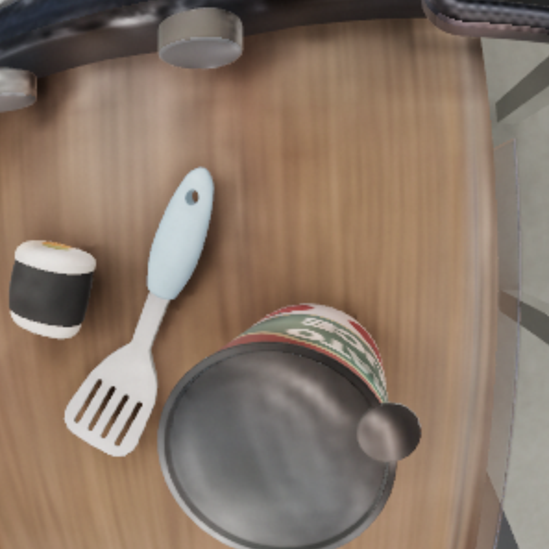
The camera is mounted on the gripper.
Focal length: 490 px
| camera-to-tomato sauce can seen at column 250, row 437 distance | 12.1 cm |
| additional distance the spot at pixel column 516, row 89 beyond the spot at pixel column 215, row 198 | 49.8 cm |
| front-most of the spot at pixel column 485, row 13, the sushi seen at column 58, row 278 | The spot at pixel column 485, row 13 |
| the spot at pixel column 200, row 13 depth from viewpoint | 14.4 cm |
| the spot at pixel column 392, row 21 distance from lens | 17.0 cm |
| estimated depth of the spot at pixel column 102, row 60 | 18.7 cm |
